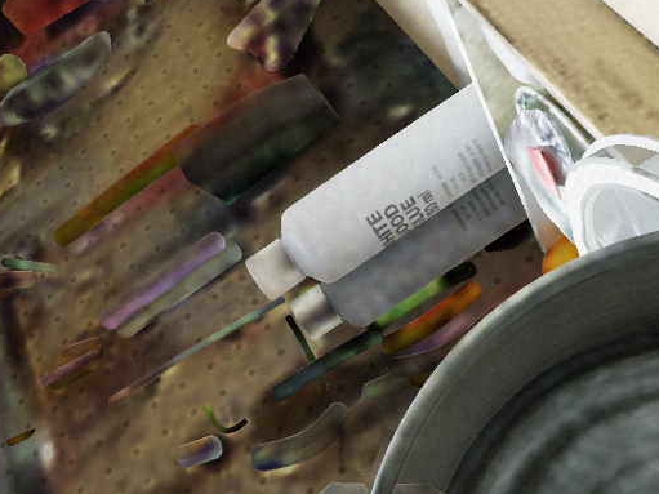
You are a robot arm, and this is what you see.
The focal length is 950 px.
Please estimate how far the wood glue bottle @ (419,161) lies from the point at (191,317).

27.0cm

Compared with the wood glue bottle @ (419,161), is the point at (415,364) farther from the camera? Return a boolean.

true

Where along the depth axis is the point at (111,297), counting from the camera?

76.5cm

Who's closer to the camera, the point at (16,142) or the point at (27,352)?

the point at (27,352)

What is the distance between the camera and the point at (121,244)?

78.9cm

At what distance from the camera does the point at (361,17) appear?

80.6cm

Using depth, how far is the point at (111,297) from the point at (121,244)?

4.9cm

